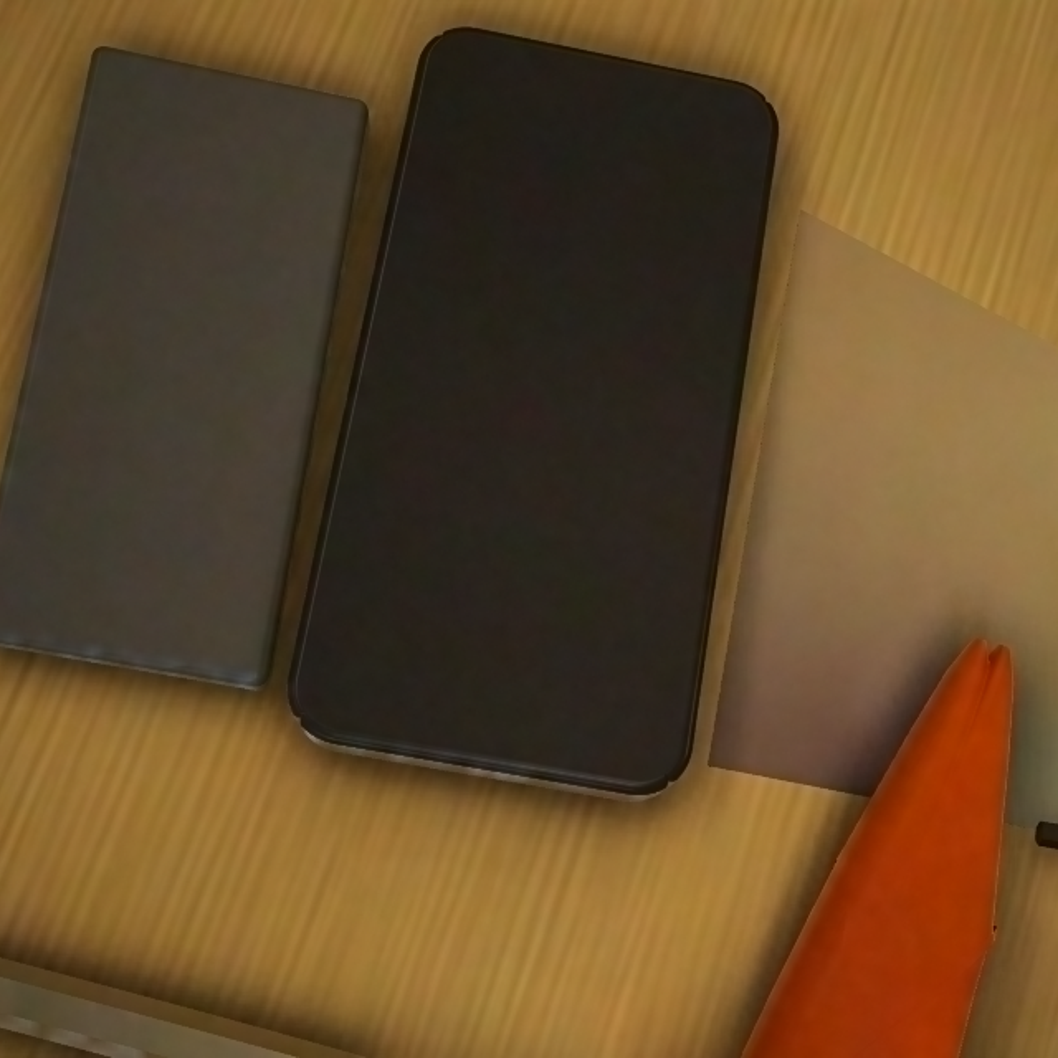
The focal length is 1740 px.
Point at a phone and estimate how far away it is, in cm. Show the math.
Location: (521, 506)
Edges: (477, 775), (621, 58)
Apparent size = sqrt((621 - 477)**2 + (775 - 58)**2) = 731 px
Actual size ~ 11.7 cm
Depth = focal length * actual size / apparent size = 1740 * 11.7 / 731 = 27.8 cm
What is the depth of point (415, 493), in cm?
25.9
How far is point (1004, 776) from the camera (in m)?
0.26
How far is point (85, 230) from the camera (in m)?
0.27
